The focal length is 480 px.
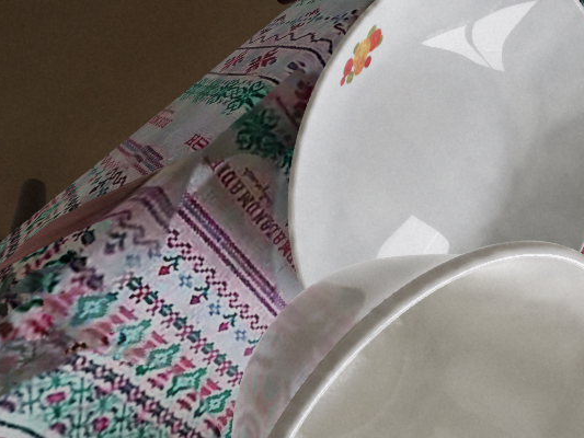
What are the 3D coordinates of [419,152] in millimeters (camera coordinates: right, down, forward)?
(58, -30, 217)

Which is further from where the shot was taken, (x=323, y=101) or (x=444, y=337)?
(x=323, y=101)

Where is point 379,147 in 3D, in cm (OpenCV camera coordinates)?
(3.8, -3.1, 20.9)

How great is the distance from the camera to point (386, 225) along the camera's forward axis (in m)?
0.221

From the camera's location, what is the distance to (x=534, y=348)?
5.16 inches

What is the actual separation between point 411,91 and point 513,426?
13.6cm

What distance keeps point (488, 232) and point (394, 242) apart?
2.44 inches

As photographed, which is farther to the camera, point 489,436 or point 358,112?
point 358,112

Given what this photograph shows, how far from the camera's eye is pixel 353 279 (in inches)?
4.08

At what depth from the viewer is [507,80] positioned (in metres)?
0.230

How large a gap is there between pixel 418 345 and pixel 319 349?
3.11 inches

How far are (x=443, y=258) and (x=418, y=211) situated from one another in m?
0.133

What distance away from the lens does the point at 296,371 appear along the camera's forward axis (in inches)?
3.35

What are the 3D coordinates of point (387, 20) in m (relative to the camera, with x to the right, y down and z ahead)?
(0.035, -0.073, 0.175)

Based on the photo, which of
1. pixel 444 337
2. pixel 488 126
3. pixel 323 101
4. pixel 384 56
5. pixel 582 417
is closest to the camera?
pixel 582 417

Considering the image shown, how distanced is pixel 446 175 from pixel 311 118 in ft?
0.311

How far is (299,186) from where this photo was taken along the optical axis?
0.170 m

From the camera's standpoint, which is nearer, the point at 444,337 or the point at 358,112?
the point at 444,337

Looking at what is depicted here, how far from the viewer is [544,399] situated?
0.439 ft

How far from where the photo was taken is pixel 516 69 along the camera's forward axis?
0.744ft

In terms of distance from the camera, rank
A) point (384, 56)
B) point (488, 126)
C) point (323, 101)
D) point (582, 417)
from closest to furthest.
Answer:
point (582, 417), point (323, 101), point (384, 56), point (488, 126)

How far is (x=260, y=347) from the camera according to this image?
0.112 m
